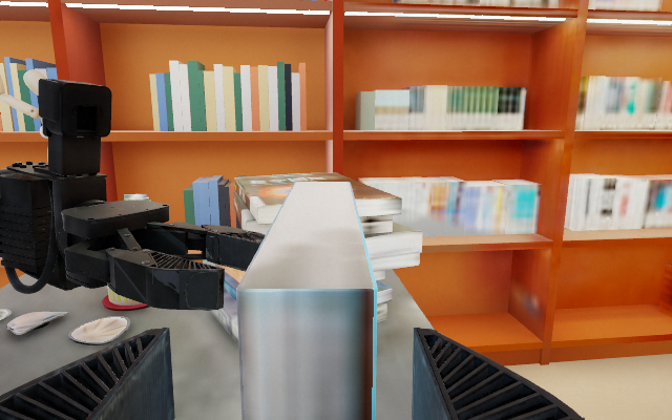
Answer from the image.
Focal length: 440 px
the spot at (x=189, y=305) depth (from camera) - 10.5 inches
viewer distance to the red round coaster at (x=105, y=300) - 23.8 inches
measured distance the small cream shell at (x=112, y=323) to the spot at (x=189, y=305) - 13.1 inches
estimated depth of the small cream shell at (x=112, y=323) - 20.9 inches
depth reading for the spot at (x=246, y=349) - 3.3 inches
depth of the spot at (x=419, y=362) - 4.1 inches
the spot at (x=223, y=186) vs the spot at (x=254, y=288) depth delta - 60.3 inches
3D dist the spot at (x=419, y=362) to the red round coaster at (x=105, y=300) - 24.0 inches
